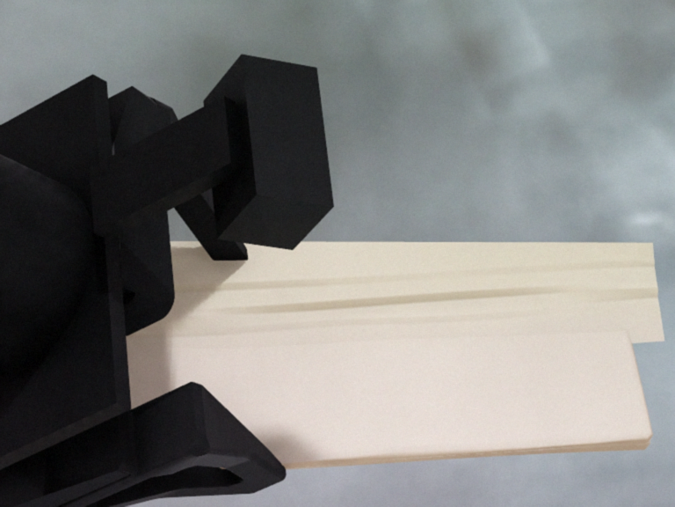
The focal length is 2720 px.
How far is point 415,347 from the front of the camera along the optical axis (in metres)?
0.83

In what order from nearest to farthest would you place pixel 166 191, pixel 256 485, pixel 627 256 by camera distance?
pixel 166 191 → pixel 256 485 → pixel 627 256

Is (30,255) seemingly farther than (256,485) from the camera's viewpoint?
No

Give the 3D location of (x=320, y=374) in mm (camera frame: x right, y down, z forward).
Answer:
(-5, 36, 818)

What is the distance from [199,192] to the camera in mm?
703

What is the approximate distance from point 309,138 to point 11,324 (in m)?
0.10

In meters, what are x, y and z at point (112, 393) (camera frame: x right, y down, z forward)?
(-0.059, 0.037, 0.713)

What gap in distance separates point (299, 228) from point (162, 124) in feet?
0.30

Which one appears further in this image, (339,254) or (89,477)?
(339,254)

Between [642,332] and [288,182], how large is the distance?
7.57 inches

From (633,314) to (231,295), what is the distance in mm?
127

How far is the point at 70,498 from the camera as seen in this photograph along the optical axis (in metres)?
0.75

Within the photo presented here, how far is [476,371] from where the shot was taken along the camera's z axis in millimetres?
828

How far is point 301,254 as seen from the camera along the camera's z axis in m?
0.83

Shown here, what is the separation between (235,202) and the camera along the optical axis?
0.69 m

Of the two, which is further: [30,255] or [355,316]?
[355,316]

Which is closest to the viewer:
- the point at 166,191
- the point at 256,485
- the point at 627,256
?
the point at 166,191

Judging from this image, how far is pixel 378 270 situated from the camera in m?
0.83

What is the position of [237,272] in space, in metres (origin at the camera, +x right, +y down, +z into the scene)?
(-0.030, 0.006, 0.827)

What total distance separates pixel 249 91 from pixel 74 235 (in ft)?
0.23

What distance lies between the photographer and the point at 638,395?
0.83 m

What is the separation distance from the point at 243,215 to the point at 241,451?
9.5 centimetres

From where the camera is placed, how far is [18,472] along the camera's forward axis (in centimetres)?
75.1
